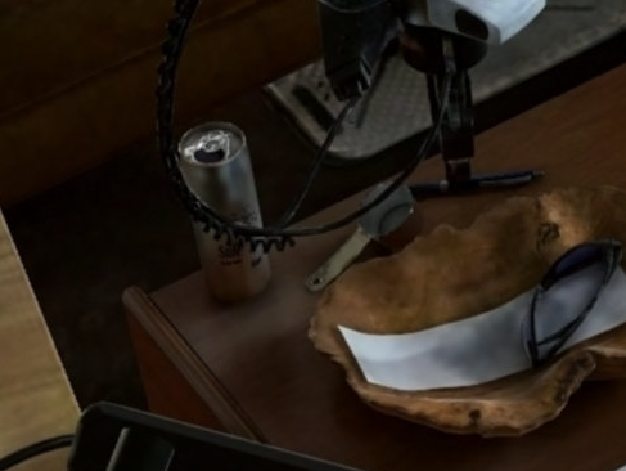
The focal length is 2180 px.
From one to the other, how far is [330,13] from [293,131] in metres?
0.87

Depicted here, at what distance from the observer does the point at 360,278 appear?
1794mm

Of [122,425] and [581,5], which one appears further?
[581,5]

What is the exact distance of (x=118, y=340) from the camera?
7.970 ft

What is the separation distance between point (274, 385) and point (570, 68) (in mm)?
1032

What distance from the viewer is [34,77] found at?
2277 mm

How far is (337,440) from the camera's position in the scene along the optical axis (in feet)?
5.64

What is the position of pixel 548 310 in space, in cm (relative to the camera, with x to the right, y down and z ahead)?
(19.2, 6.1, 177.9)

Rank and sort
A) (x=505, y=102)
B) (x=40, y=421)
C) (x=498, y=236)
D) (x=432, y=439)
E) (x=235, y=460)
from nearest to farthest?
(x=235, y=460), (x=40, y=421), (x=432, y=439), (x=498, y=236), (x=505, y=102)

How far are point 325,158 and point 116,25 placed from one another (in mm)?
399

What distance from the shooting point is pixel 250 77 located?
2.44 metres

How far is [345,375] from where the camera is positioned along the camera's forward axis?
5.815 feet

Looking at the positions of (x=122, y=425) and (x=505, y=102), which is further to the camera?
(x=505, y=102)

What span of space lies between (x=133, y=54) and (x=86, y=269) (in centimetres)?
30.9

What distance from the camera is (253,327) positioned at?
5.990 feet

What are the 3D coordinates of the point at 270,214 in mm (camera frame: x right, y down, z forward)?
(-50, -25, 2555)

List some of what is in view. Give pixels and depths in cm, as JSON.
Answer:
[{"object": "white paper strip", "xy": [405, 357], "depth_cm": 175.4}, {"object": "silver scoop", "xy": [393, 227], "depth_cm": 188.5}, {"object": "sunglasses", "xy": [576, 258], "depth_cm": 179.0}, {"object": "blue pen", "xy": [467, 184], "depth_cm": 191.5}, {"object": "brown bowl", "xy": [423, 291], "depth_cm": 179.7}]

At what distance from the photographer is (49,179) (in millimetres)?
2364
